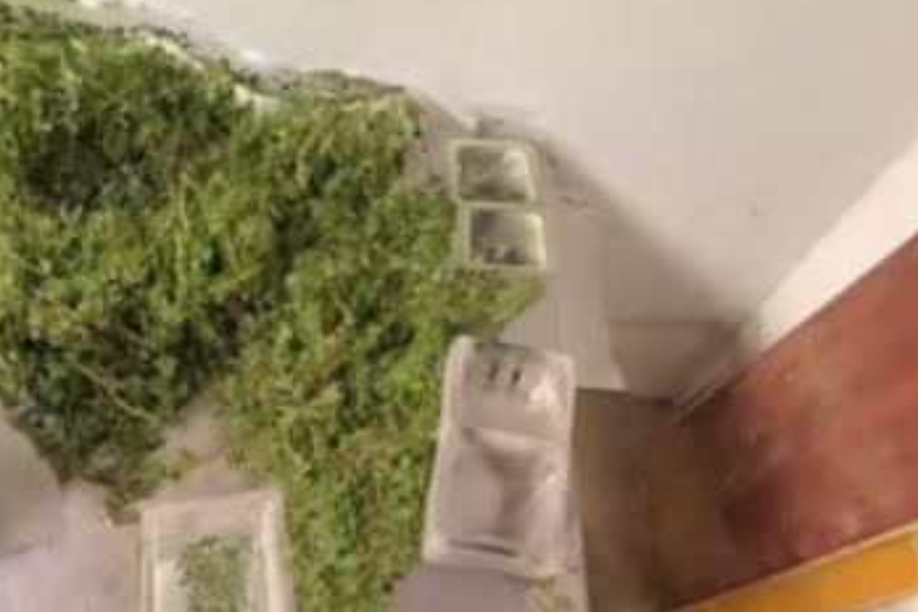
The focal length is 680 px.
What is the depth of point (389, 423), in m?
0.780
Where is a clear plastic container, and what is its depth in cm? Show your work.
Location: (233, 602)
Edges: (142, 589), (290, 571)
Size in pixels = sqrt((290 - 142)**2 + (589 - 571)**2) = 149 px
Physical size ~ 11.3 cm
Depth = focal length * physical size / size in pixels = 680 * 11.3 / 149 = 51.6 cm
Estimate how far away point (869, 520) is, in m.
1.066
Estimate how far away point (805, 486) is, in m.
1.194
